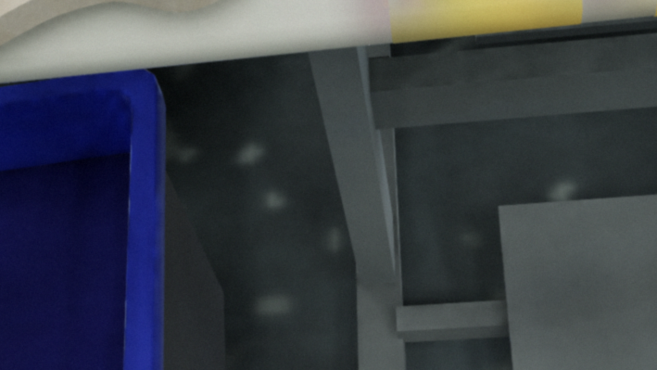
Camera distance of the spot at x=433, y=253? 123.2 centimetres
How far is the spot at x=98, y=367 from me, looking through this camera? 85.8 centimetres
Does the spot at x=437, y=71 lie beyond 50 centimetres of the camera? Yes
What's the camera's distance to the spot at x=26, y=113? 92.0 centimetres
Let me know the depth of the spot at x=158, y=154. 86.5 centimetres
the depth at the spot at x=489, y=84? 95.2 centimetres
